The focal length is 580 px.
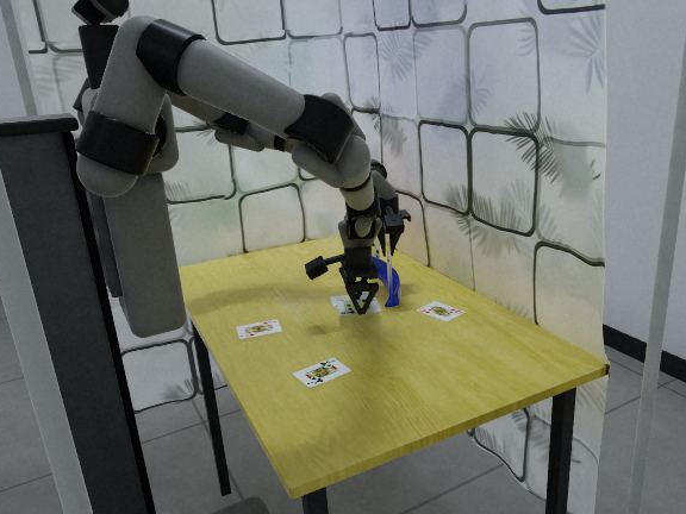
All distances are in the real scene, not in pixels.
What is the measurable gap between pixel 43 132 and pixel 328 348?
60.1 centimetres

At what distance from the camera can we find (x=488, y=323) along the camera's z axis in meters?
1.178

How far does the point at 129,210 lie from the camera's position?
93.5cm

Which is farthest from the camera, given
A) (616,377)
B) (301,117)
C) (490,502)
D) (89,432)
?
(616,377)

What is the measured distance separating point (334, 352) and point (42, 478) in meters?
1.433

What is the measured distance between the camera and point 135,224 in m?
0.945

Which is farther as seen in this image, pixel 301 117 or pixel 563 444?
pixel 563 444

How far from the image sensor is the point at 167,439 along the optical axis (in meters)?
2.138

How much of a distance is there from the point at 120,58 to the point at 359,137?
33.8 centimetres

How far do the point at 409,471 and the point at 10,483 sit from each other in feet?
4.327

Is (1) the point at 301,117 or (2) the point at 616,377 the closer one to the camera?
(1) the point at 301,117

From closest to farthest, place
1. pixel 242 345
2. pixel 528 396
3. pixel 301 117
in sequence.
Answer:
pixel 301 117 < pixel 528 396 < pixel 242 345

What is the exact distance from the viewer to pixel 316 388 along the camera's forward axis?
0.996 metres

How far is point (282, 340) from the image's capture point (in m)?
1.173

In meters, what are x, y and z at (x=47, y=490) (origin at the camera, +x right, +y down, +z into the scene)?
(-0.954, 0.758, 1.935)

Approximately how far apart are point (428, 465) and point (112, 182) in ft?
4.765

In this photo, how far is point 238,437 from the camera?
2115 mm

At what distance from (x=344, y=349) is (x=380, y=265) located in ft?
1.310

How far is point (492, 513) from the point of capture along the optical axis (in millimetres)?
1664

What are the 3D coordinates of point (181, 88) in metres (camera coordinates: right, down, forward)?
(-0.219, -0.230, 0.805)

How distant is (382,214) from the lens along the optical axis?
130.1 centimetres

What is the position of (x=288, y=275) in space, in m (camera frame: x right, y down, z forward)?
(-0.140, 0.048, 1.520)

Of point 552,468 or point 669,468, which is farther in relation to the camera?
point 669,468
